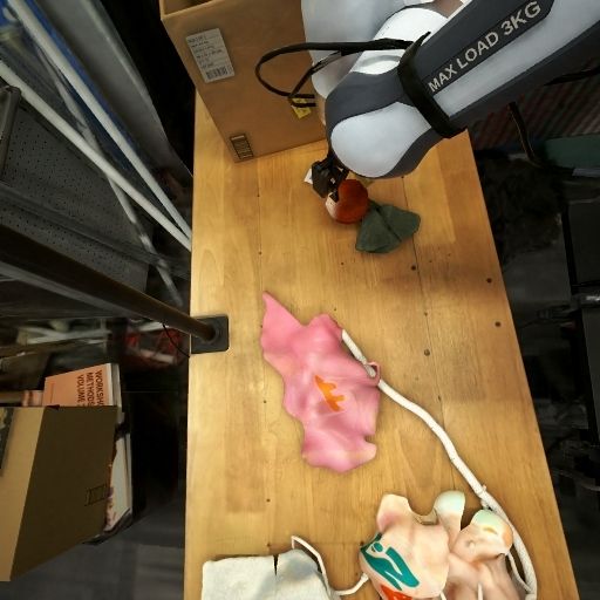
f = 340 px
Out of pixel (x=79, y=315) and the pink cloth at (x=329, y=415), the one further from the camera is pixel (x=79, y=315).
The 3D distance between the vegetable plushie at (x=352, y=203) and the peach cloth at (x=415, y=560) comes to 22 in.
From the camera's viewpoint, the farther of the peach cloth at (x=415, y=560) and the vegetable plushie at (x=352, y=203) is the vegetable plushie.
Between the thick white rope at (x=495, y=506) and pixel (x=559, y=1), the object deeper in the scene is the thick white rope at (x=495, y=506).
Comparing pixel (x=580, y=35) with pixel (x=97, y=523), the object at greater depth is pixel (x=97, y=523).
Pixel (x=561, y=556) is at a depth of 20 in.
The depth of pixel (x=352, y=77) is 11 in.
